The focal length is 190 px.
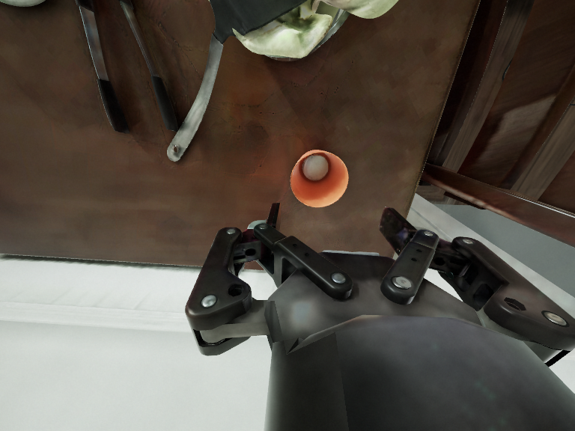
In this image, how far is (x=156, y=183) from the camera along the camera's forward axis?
0.36 metres

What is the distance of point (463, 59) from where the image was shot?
299 millimetres

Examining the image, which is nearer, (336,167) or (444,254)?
(444,254)

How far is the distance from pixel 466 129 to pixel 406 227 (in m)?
1.25

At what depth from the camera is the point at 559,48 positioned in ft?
0.67

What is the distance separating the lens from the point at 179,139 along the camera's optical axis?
0.31 metres

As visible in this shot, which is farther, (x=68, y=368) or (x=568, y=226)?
(x=68, y=368)

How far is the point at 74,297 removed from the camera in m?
0.38

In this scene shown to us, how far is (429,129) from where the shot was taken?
29.0 centimetres

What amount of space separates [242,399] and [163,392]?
0.11 meters

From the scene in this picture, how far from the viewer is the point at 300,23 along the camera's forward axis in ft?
0.62

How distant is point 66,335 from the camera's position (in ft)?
1.07

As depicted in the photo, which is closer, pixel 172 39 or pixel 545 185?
pixel 172 39

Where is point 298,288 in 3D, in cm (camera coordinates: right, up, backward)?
(0.5, -3.1, -7.9)

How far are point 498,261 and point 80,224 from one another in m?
0.64

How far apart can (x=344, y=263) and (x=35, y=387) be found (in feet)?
1.54

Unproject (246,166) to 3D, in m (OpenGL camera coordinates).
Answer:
(-0.072, 0.086, -0.332)
